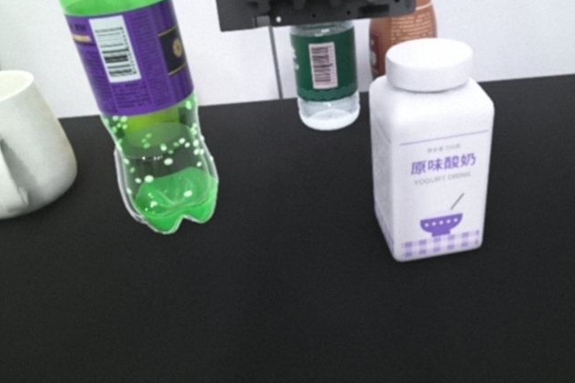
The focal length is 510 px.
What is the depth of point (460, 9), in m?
0.50
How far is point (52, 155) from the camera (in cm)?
39.8
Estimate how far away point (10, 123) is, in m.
0.37
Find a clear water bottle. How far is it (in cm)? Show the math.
Position in the image: (318, 59)
Endpoints: (294, 79), (357, 73)
Apparent span = √((357 − 294)² + (79 − 73)²) = 63 px
Real span ≈ 5.7 cm
Depth = focal length × real span / apparent span = 510 × 5.7 / 63 = 46.1 cm
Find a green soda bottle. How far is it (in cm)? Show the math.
Position in the image: (136, 93)
Endpoints: (96, 104), (191, 72)
Apparent span = √((191 − 96)² + (104 − 72)²) = 100 px
Real span ≈ 6.0 cm
Depth = focal length × real span / apparent span = 510 × 6.0 / 100 = 30.6 cm
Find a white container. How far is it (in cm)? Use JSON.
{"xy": [421, 140], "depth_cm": 27.1}
